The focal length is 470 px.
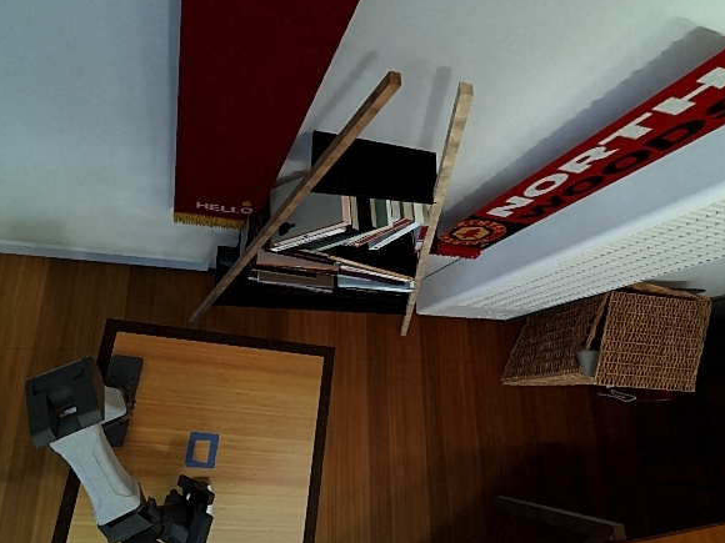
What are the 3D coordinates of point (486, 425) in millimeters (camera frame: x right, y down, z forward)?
(543, 671, 2054)

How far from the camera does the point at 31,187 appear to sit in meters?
1.143

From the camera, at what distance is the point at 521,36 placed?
2.335ft

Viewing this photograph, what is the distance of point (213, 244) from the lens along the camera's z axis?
5.068 ft

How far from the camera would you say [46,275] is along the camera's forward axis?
1577mm

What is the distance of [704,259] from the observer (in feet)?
4.402

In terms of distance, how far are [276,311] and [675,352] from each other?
158.9cm

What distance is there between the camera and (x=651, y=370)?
178.6 centimetres

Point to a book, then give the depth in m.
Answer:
(276, 261), 1.224 m

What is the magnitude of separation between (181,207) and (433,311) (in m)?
1.173

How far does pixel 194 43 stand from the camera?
2.018ft

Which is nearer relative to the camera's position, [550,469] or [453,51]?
[453,51]

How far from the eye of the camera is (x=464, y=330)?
2.147 meters

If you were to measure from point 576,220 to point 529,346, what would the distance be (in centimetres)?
101.1

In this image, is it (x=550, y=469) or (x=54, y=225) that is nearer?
(x=54, y=225)

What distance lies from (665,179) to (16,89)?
1.284 m

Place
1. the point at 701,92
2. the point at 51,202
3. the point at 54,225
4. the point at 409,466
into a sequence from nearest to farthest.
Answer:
the point at 701,92 < the point at 51,202 < the point at 54,225 < the point at 409,466

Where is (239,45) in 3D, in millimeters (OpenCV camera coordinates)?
(-166, -305, 623)
